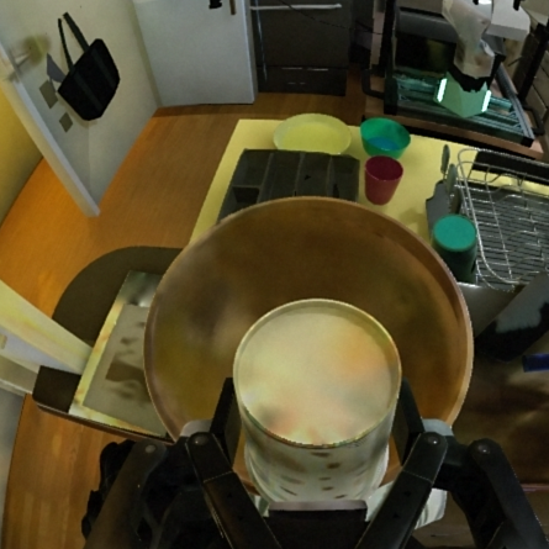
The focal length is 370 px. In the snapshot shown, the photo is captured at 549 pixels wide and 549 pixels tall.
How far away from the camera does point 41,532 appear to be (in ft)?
3.79

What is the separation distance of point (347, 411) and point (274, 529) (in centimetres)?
4.7

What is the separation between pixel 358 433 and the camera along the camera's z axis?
0.11 m

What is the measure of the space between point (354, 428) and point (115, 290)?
454mm

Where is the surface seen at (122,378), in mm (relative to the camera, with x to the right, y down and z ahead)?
(-188, 121, 410)

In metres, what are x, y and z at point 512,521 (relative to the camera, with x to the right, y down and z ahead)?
(0.070, 0.071, 0.074)

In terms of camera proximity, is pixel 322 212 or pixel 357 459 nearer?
pixel 357 459

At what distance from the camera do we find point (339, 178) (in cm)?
76.9

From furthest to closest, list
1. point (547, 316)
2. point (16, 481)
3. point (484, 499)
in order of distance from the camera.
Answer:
1. point (16, 481)
2. point (547, 316)
3. point (484, 499)

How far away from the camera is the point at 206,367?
0.36 meters

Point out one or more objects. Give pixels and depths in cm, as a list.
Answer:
- paper cup (305,369): 12.8 cm
- dark rectangular block (510,344): 35.4 cm

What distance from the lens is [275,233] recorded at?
0.39 m

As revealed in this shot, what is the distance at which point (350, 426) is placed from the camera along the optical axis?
112mm

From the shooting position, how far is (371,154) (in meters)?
0.78

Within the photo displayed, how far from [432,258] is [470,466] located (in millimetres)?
233

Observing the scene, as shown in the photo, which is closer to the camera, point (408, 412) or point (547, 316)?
point (408, 412)

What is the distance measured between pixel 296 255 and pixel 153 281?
7.90 inches

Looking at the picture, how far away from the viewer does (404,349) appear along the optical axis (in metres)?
0.35
